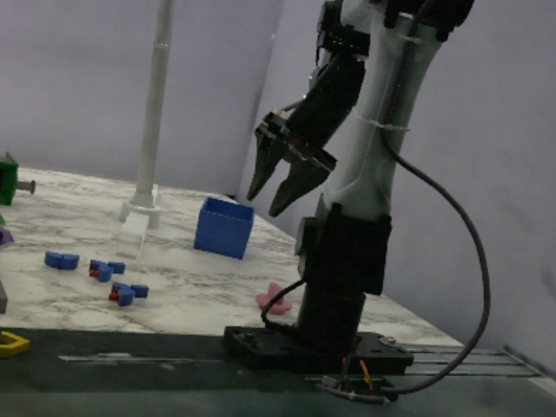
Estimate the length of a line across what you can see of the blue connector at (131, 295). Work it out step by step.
True size ~ 3.8 cm
Endpoints: (110, 293), (147, 297)
Size in the image = sqrt((147 - 110)**2 + (297 - 293)**2) = 37 px
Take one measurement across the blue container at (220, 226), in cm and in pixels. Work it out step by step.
True size ~ 7.4 cm
Endpoints: (197, 221), (249, 234)
Size in the image = sqrt((249 - 197)**2 + (234 - 221)**2) = 54 px
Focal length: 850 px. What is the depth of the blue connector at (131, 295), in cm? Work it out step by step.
Distance = focal length * true size / size in the image = 850 * 3.8 / 37 = 87.3 cm
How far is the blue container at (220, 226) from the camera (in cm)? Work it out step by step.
Distance = focal length * true size / size in the image = 850 * 7.4 / 54 = 116.5 cm
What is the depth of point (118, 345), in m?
0.779
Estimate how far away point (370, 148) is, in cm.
81.4
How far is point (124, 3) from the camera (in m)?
1.478
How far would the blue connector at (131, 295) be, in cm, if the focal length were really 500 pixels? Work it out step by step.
Distance = focal length * true size / size in the image = 500 * 3.8 / 37 = 51.4 cm
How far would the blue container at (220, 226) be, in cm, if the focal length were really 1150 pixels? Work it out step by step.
Distance = focal length * true size / size in the image = 1150 * 7.4 / 54 = 157.6 cm
